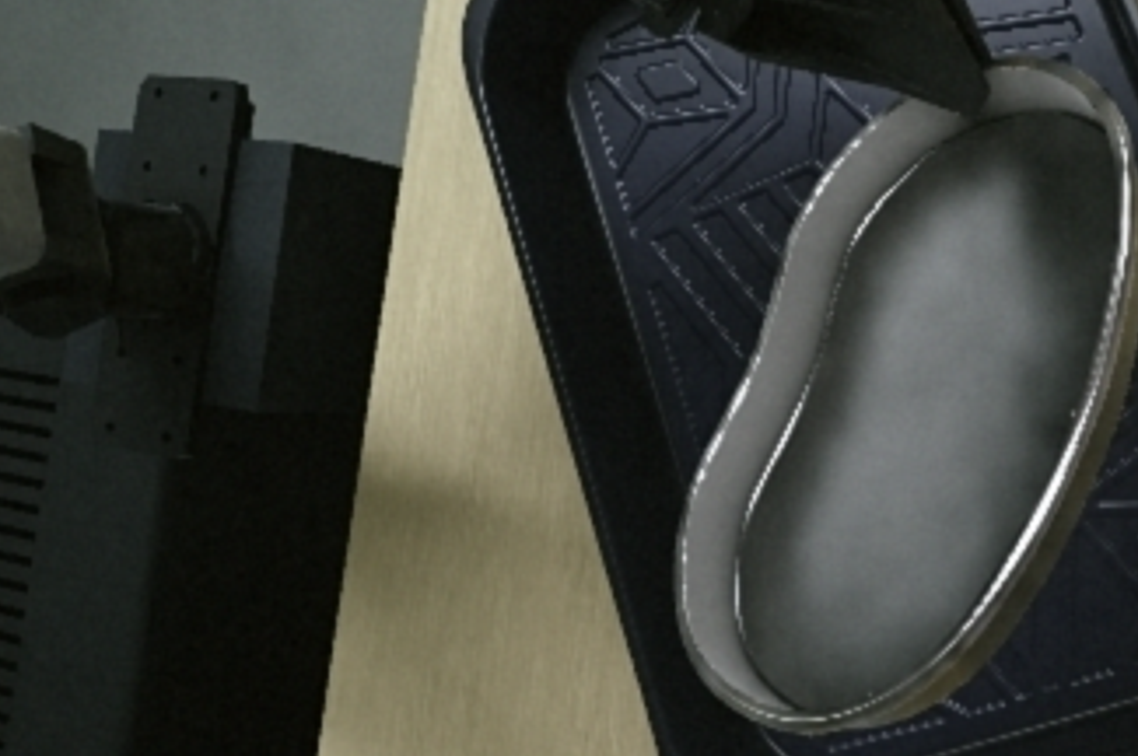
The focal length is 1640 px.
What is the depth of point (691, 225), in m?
0.74
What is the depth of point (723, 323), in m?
0.72
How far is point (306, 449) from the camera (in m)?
1.10
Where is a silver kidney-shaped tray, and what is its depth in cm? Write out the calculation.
Position in the image: (863, 421)
Endpoints: (794, 730), (1059, 63)
Size in pixels = sqrt((1059 - 794)**2 + (730 - 63)**2) = 718 px
Real size ~ 19.5 cm
Depth = focal length * real size / size in pixels = 1640 * 19.5 / 718 = 44.5 cm
